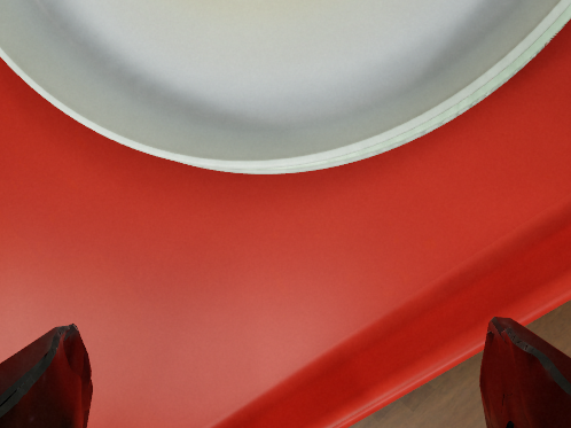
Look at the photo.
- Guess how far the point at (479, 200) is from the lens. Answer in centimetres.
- 16.6 centimetres
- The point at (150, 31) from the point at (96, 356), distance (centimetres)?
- 11.0 centimetres
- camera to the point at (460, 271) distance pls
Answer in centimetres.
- 17.0 centimetres
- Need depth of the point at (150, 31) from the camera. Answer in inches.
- 6.7 inches
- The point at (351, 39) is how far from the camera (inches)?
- 6.1 inches
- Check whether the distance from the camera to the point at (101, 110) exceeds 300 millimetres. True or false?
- False
